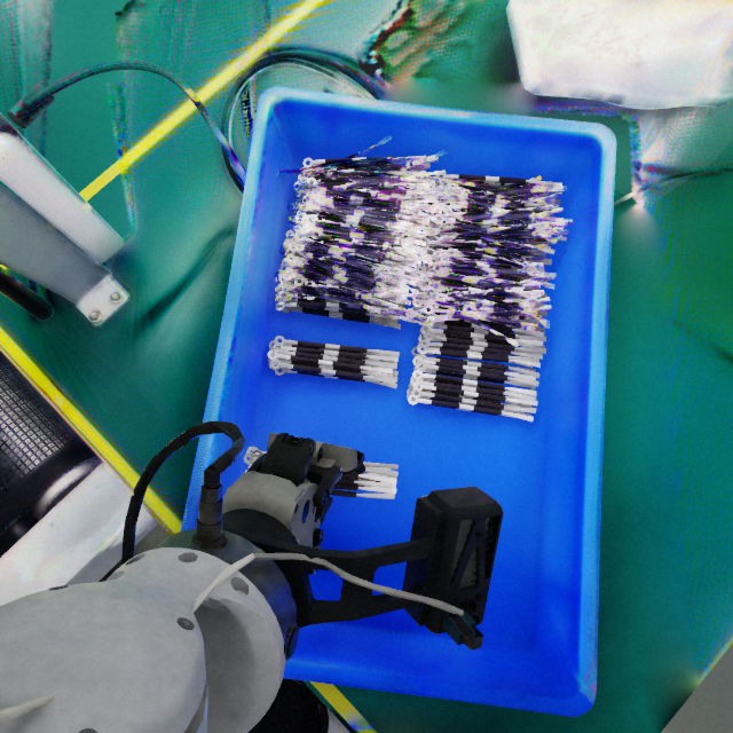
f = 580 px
The grey post at x=55, y=215 nearer to the lens than the spot at pixel x=268, y=640? (yes/no) Answer: No.
Estimate the true distance between the grey post at x=55, y=215 and the spot at pixel x=348, y=181. Answer in inches. Reply in plain English. Answer: Around 8.9 in.
What is the depth value of the spot at pixel x=375, y=218 in inches? Reply in plain English. Answer: It's roughly 18.7 in from the lens.
Give me the depth of the spot at pixel x=550, y=380. Answer in inches. Reply in plain English. Answer: I'd estimate 19.1 in.
For this image, determine the depth of the spot at pixel x=450, y=624. Answer in inches. Reply in plain English. Answer: The spot at pixel x=450, y=624 sits about 10.8 in away.
